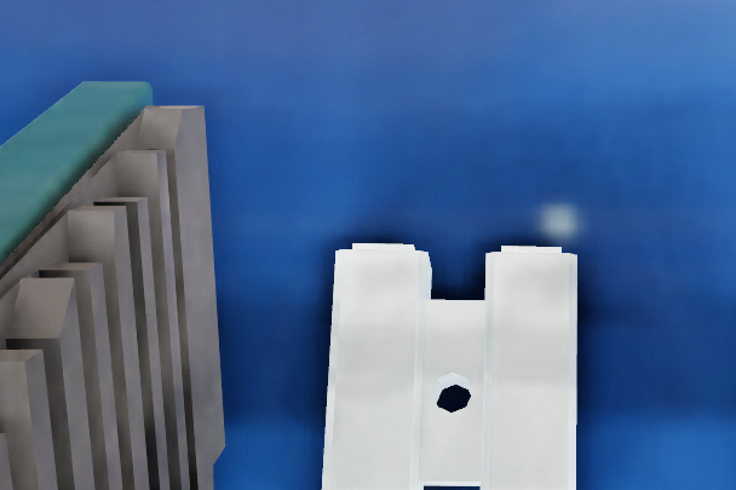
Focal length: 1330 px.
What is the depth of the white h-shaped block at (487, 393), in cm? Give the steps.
Real span ~ 1.7 cm
Edges: (328, 392), (576, 394)
Apparent span = sqrt((576 - 328)**2 + (394 - 392)**2) = 248 px
Depth = focal length * real span / apparent span = 1330 * 1.7 / 248 = 9.1 cm
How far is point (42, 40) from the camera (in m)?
0.107
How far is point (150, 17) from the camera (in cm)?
10.9
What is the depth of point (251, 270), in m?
0.103
